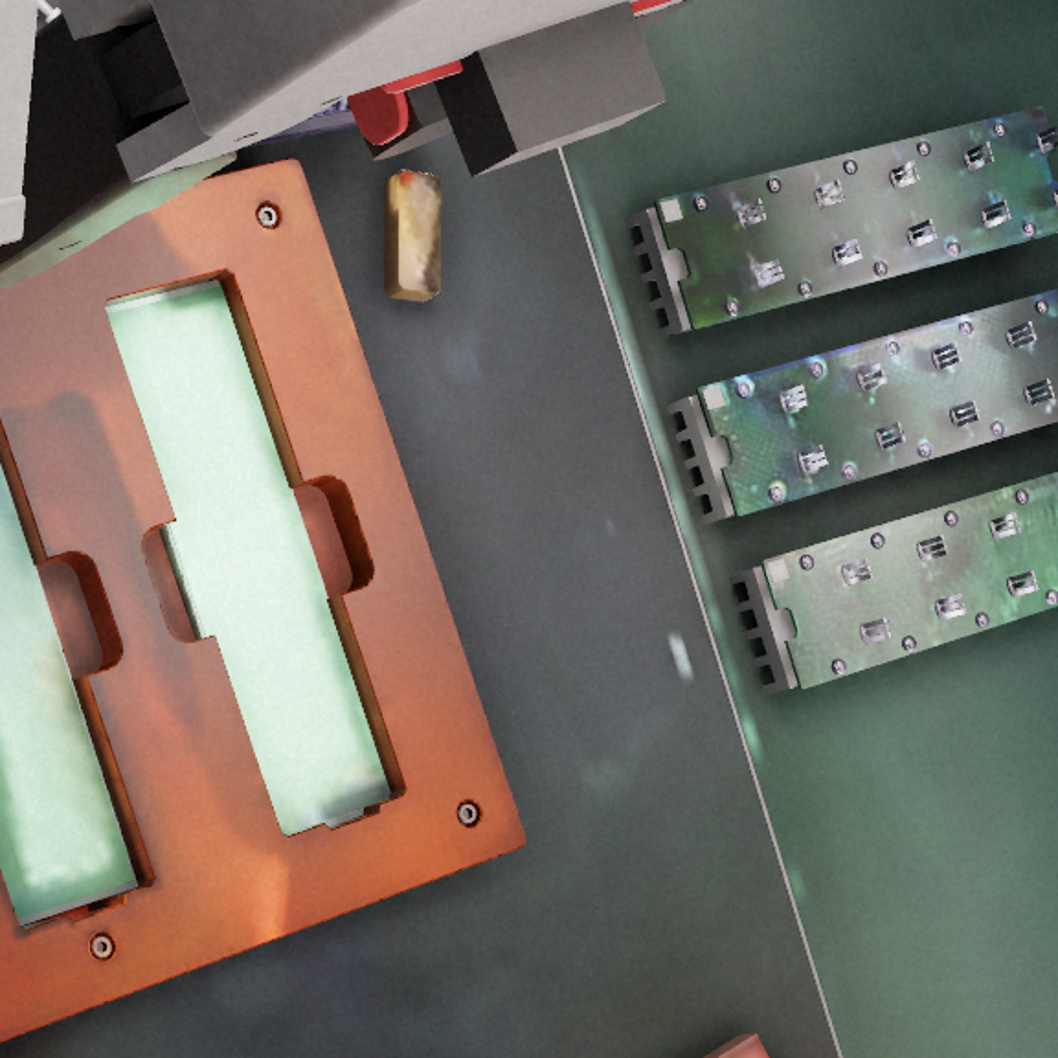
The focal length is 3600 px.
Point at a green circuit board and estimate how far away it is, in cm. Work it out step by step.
Pixel: (937, 572)
Opposite edges: (938, 509), (976, 633)
Size in the image = √((976 - 938)² + (633 - 509)²) = 130 px
True size ≈ 4.2 cm
Distance = focal length · true size / size in the image = 3600 · 4.2 / 130 = 116.3 cm
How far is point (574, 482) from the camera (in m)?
1.13
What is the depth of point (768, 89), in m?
1.19
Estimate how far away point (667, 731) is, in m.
1.13
